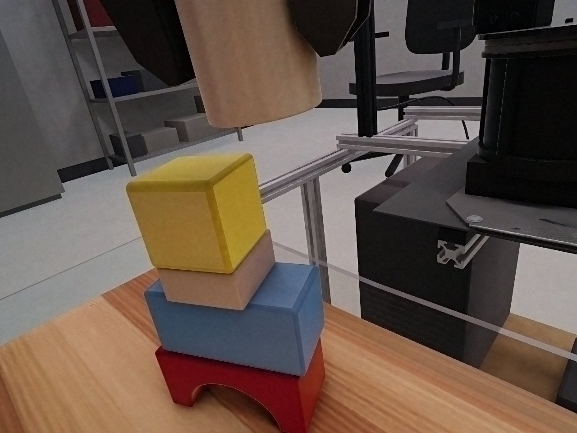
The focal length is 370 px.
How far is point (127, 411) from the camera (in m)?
0.16
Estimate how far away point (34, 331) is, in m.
0.22
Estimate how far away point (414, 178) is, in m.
0.55
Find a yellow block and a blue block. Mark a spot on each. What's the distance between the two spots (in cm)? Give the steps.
Yellow block: pixel (183, 217), depth ~ 10.4 cm
Blue block: pixel (278, 329), depth ~ 11.8 cm
Offset in the image plane ~ 4.5 cm
Depth offset = 11.8 - 10.4 = 1.4 cm
Distance = sqrt(offset in the image plane**2 + depth offset**2) = sqrt(4.5**2 + 1.4**2) = 4.7 cm
